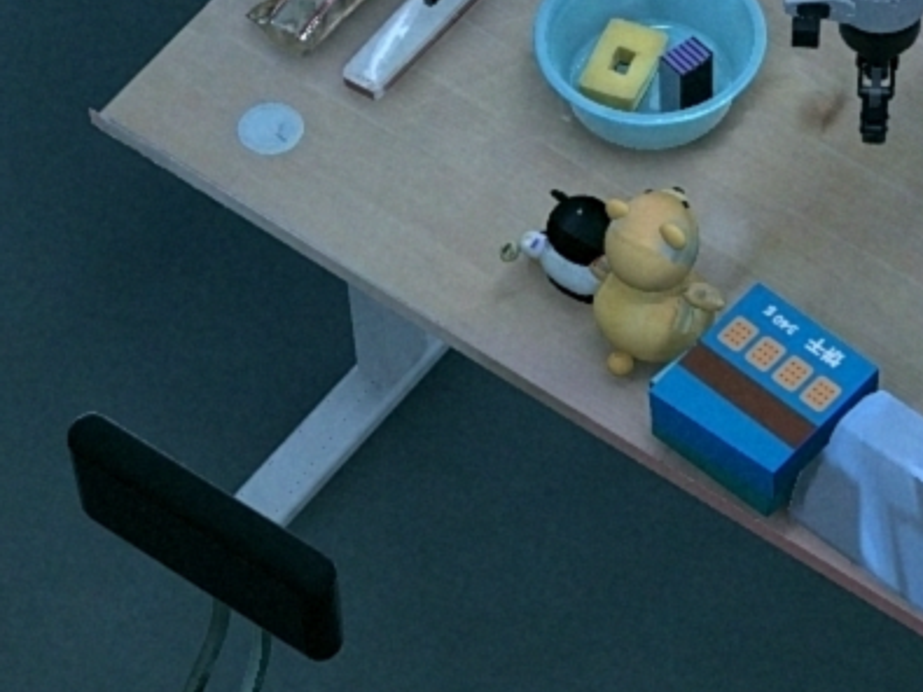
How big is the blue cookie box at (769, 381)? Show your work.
Real size ≈ 16.5 cm
Edge pixels: (703, 455), (820, 327)
Size in pixels = √((820 − 703)² + (455 − 327)²) = 173 px
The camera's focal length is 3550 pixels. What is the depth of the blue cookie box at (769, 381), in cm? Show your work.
Distance from the camera = focal length × real size ÷ size in pixels = 3550 × 16.5 ÷ 173 = 338.6 cm
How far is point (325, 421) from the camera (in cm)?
428.5
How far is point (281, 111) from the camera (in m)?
3.672
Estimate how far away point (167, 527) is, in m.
3.194
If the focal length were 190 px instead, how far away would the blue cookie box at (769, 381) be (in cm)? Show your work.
Distance from the camera = focal length × real size ÷ size in pixels = 190 × 16.5 ÷ 173 = 18.1 cm
